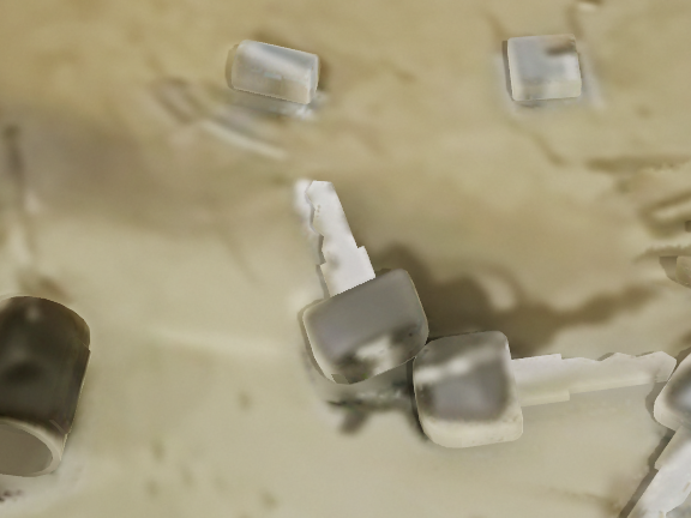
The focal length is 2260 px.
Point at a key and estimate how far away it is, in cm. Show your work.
Position in the image: (476, 399)
Edges: (415, 397), (676, 362)
Apparent span = √((676 - 415)² + (397 - 362)²) = 263 px
Physical span ≈ 4.2 cm
Distance = focal length · physical span / apparent span = 2260 · 4.2 / 263 = 36.1 cm
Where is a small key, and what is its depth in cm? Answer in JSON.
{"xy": [384, 339], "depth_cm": 36.0}
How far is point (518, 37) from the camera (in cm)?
40.1
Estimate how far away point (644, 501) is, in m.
0.347
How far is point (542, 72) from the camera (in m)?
0.396
